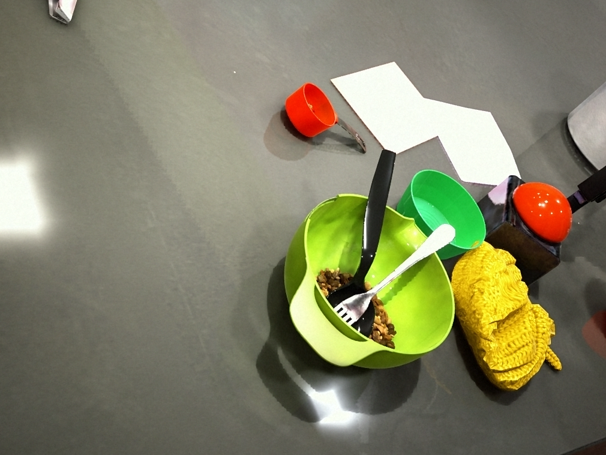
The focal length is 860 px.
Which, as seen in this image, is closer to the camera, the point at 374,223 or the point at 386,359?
the point at 386,359

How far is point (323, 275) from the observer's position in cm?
93.4

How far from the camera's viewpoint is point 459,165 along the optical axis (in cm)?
124.0

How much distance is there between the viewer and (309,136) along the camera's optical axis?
3.507 feet

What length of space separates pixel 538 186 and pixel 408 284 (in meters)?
0.27

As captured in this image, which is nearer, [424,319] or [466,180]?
[424,319]

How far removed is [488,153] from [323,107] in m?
0.33

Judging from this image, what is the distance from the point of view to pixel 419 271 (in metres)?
0.95

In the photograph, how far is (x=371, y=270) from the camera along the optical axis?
0.97 m

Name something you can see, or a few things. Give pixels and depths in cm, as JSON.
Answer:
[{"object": "small red measuring cup", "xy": [300, 107], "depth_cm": 104.3}, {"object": "white napkin", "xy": [477, 143], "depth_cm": 130.3}, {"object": "black spoon", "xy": [380, 185], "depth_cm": 92.8}, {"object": "fork", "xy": [360, 304], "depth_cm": 89.9}, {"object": "yellow cloth", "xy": [482, 314], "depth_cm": 97.8}]

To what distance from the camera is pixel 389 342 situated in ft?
2.99

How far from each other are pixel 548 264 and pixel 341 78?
0.38 meters

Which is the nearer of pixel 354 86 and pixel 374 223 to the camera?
pixel 374 223

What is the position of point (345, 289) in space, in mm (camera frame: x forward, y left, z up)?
(907, -45, -65)

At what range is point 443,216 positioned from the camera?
1.14m

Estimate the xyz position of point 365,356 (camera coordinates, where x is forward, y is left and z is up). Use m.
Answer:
(0.795, -0.058, -0.119)

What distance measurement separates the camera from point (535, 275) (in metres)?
1.13

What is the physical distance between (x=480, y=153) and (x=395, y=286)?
40.6cm
